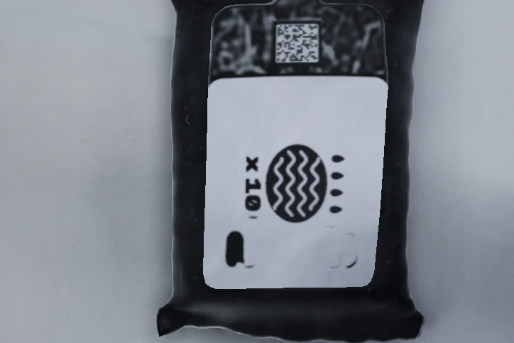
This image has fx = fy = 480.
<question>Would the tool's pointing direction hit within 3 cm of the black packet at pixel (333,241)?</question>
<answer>yes</answer>
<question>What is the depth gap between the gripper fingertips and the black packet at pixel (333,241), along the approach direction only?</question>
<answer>Roughly 5.0 cm.</answer>
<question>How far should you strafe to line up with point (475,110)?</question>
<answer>Just about 6.9 cm right.</answer>
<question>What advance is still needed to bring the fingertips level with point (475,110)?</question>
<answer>Point (475,110): 10.3 cm.</answer>
